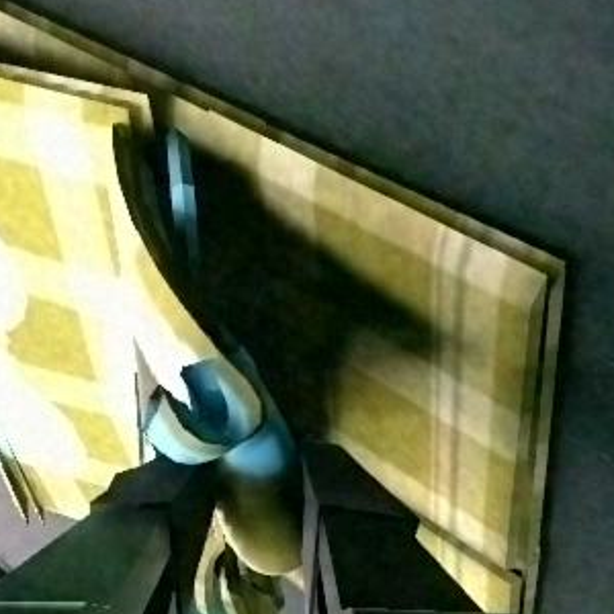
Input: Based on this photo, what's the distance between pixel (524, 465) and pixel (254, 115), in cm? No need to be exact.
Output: 8 centimeters
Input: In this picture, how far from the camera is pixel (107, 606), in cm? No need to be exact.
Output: 13 centimeters
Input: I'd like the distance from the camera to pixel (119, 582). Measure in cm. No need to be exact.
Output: 13 centimeters
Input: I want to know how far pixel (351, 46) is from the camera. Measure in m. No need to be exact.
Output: 0.18 meters
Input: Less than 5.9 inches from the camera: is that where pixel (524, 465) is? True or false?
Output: false
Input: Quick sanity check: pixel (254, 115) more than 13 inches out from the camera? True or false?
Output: false
